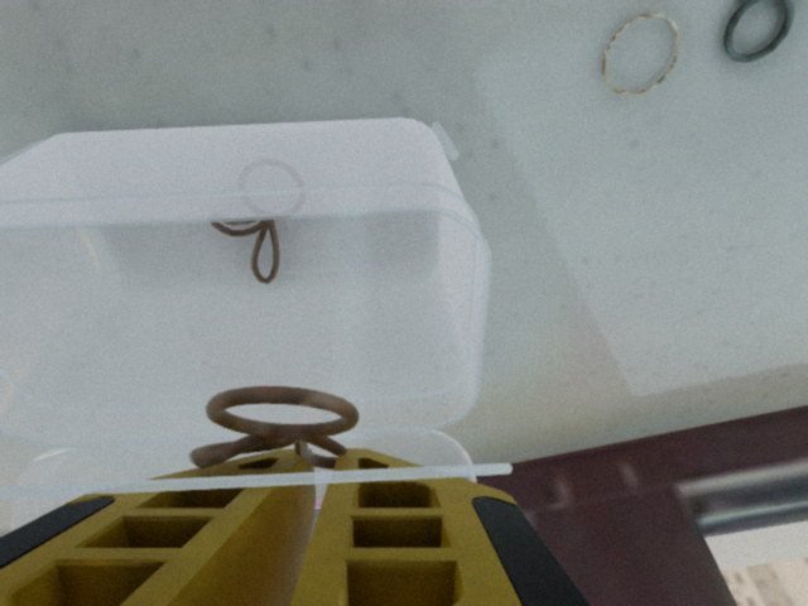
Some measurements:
The alignment correction needed for the dark grey ring at pixel (789, 20) in the gripper frame is 0.115 meters right and 0.090 meters up.
The dark grey ring at pixel (789, 20) lies at roughly 0.128 meters from the camera.
